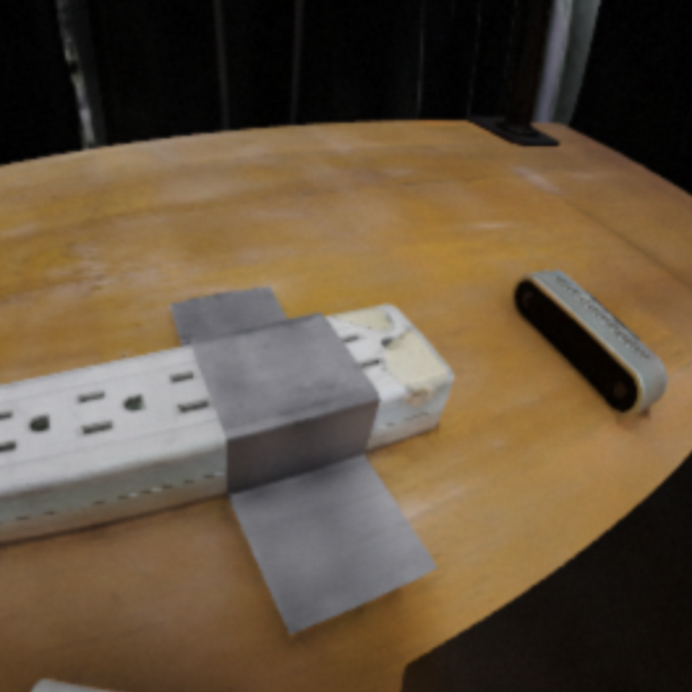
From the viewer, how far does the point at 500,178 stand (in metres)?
0.401

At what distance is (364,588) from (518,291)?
0.530 ft

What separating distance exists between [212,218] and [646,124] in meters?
0.542

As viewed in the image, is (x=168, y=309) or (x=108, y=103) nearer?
(x=168, y=309)

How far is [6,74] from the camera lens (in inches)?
12.97

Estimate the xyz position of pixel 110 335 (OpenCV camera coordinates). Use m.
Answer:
(-0.097, -0.004, 0.203)

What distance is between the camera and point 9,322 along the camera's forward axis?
200 mm

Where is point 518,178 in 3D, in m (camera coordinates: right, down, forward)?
(0.146, -0.133, 0.408)

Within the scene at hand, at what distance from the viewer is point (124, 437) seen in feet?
0.431

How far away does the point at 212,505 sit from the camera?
0.151m

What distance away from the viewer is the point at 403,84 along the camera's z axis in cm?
50.5

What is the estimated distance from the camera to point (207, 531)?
0.143 metres

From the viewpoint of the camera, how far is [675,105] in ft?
1.657

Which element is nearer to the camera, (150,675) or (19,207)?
(150,675)

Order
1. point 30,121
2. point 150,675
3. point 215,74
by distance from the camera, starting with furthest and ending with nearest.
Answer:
point 215,74, point 30,121, point 150,675

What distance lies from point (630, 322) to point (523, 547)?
163 mm

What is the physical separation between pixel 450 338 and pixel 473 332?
0.013 metres
